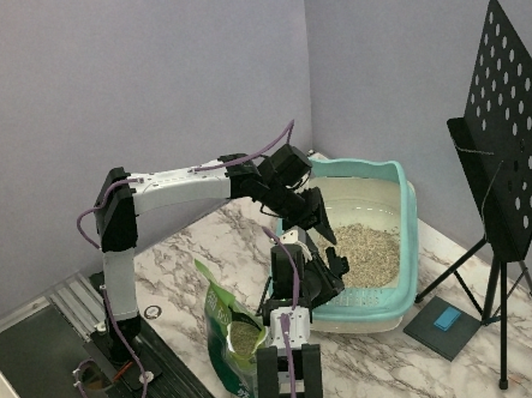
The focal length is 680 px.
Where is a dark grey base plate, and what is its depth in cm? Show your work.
Pixel: (425, 317)
Endpoints: (419, 312), (467, 342)
Size in the image = sqrt((467 - 419)^2 + (342 - 312)^2) = 57 px
Actual size ≈ 12.7 cm
Depth = focal length * actual size / size in the image = 680 * 12.7 / 57 = 151.5 cm
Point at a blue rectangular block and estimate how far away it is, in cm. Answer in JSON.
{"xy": [446, 323], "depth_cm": 150.9}
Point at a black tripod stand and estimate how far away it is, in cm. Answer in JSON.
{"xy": [495, 185], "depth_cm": 119.7}
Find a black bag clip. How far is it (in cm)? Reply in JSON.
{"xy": [341, 263], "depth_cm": 141.0}
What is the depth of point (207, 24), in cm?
157.3
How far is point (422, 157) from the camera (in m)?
1.689
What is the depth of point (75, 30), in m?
1.365
